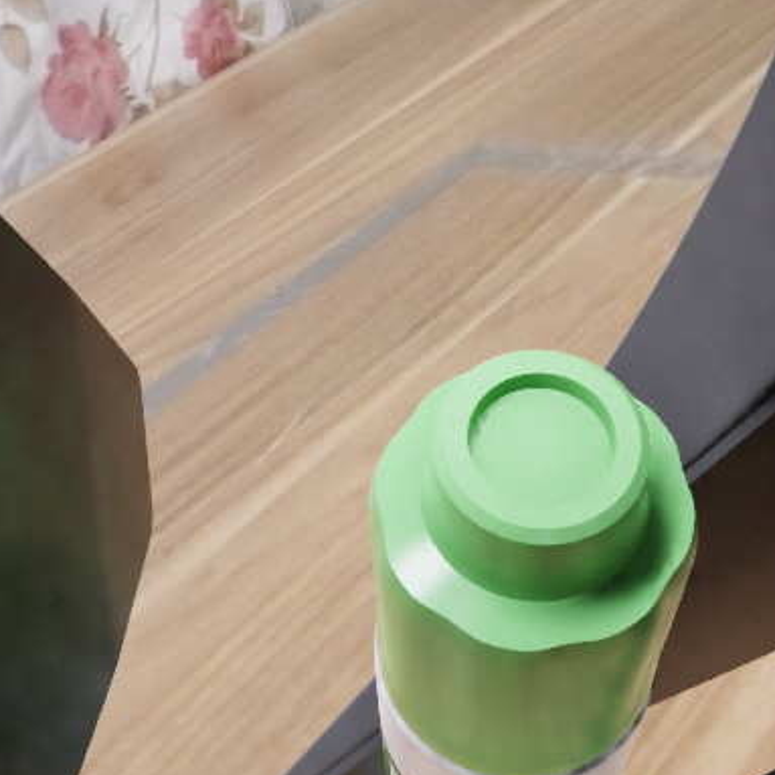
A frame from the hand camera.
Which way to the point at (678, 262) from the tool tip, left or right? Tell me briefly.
Looks like right.
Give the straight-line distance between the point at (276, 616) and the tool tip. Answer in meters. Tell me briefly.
approx 0.314 meters
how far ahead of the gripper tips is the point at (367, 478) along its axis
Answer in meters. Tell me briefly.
About 0.293 meters, forward only.
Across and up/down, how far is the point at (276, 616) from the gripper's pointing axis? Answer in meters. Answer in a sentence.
To line the gripper up with the point at (276, 616) in its own frame, it should move 0.040 meters left and 0.202 meters down.
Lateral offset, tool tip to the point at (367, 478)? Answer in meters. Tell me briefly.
0.018 meters left to line up with the point at (367, 478).
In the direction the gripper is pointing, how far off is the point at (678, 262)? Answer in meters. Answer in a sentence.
I'd say 0.020 meters.
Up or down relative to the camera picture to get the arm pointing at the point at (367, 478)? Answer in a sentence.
The answer is down.
